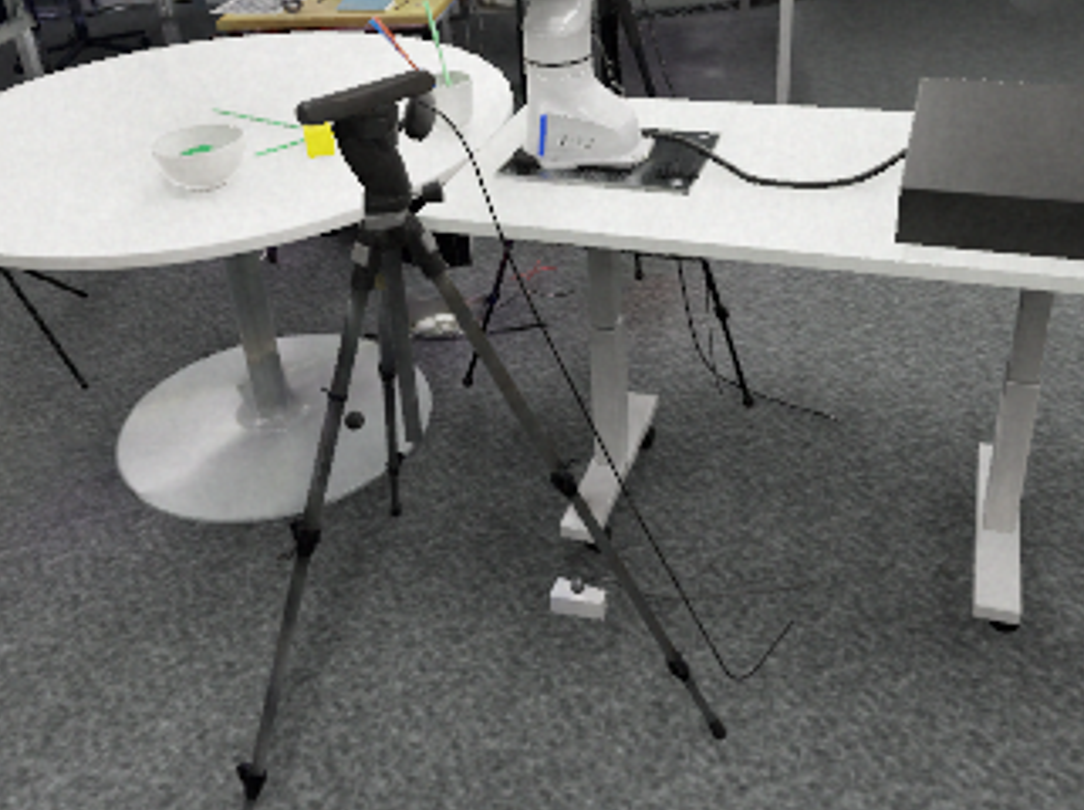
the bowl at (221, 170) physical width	0.14 metres
